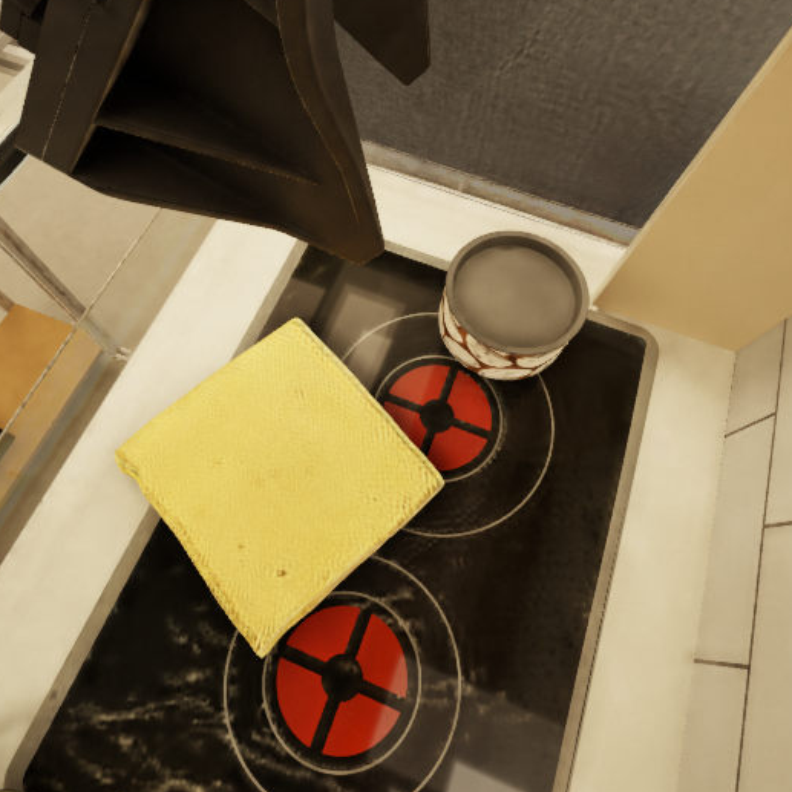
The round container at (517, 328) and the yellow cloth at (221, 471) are 5.6 in apart.
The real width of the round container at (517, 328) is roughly 2.5 in.
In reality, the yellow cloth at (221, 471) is 3.9 in wide.
